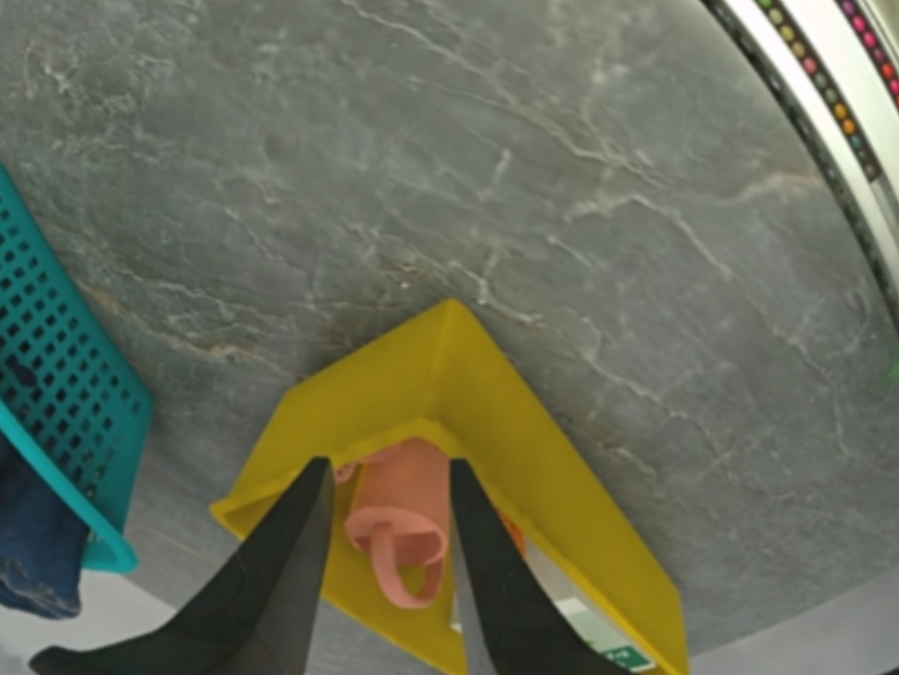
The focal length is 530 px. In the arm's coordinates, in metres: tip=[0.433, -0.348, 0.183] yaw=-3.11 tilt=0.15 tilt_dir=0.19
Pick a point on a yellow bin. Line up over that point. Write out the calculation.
Yellow bin: at (422, 362)
Where the gripper would land: (452, 255)
Offset right in the image ≈ -0.006 m
Offset up in the image ≈ -0.021 m
Image right, in the arm's axes = (cos(yaw), sin(yaw)) = (cos(-3.11), sin(-3.11)) = (-1.000, -0.032)
Image up, in the arm's axes = (-sin(yaw), cos(yaw)) = (0.032, -1.000)
Move = offset right * image right + offset up * image up = -0.006 * (-1.000, -0.032) + (-0.021) * (0.032, -1.000) = (0.005, 0.021) m
New position = tip + move = (0.433, -0.348) + (0.005, 0.021) = (0.438, -0.327) m
Length of the move = sqrt(0.005^2 + 0.021^2) = 0.022 m
Lined up before moving (within 0.02 m)? 0.022 >= 0.02, so no
